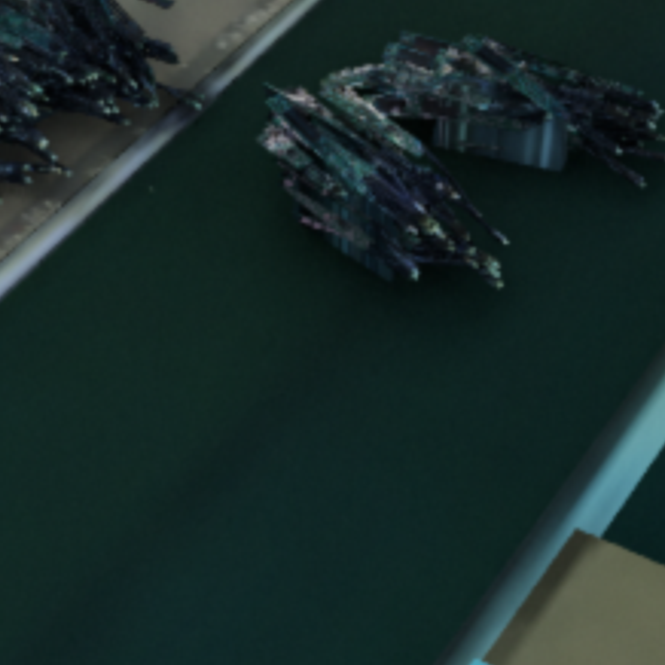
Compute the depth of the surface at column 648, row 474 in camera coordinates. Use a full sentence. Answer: In camera coordinates, the surface at column 648, row 474 has a depth of 1153 millimeters.
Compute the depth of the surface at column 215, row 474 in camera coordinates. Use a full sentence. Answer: In camera coordinates, the surface at column 215, row 474 has a depth of 1162 millimeters.
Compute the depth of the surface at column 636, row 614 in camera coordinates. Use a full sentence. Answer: In camera coordinates, the surface at column 636, row 614 has a depth of 1072 millimeters.
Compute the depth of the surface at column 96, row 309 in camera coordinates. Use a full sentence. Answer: In camera coordinates, the surface at column 96, row 309 has a depth of 1263 millimeters.
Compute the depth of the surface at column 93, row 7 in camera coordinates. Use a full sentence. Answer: In camera coordinates, the surface at column 93, row 7 has a depth of 1367 millimeters.
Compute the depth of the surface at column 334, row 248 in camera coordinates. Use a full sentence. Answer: In camera coordinates, the surface at column 334, row 248 has a depth of 1303 millimeters.
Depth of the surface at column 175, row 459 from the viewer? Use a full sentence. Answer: The surface at column 175, row 459 sits 1171 millimeters from the camera.
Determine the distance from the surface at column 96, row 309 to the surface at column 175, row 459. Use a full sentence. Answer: The straight-line distance between the surface at column 96, row 309 and the surface at column 175, row 459 is 152 millimeters.
